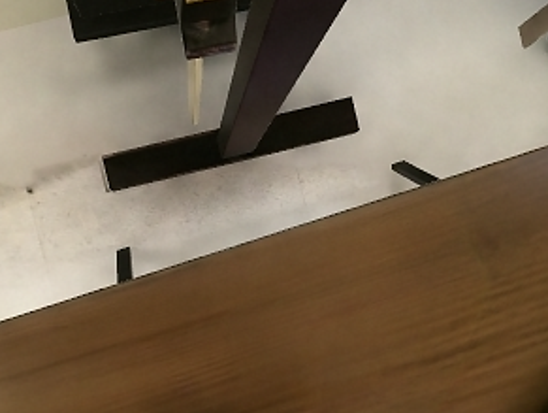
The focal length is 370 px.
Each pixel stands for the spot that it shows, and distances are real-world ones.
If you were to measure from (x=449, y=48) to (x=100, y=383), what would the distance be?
1.094 meters

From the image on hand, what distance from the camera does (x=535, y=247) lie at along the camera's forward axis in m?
0.165

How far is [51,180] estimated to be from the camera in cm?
76.0

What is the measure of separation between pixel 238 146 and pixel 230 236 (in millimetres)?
204

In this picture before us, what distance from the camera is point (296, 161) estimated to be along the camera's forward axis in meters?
0.905

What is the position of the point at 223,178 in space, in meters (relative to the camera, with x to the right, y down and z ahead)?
(-0.138, -0.056, 0.857)

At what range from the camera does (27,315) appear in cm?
11.2

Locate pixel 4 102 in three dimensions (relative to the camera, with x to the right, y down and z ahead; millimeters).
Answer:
(-628, -235, 761)

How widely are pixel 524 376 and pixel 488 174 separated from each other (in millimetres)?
78

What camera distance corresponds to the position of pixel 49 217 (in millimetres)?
746

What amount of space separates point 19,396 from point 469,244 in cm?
17.9

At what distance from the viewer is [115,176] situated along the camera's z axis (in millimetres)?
775

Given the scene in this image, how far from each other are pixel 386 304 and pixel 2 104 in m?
0.948

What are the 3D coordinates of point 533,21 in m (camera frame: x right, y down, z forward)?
(0.179, -0.129, 0.348)

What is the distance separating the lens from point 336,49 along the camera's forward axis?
967mm

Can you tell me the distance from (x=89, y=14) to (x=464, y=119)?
33.46 inches

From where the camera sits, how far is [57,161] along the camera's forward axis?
77.0 centimetres

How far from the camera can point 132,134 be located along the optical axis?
2.695 ft
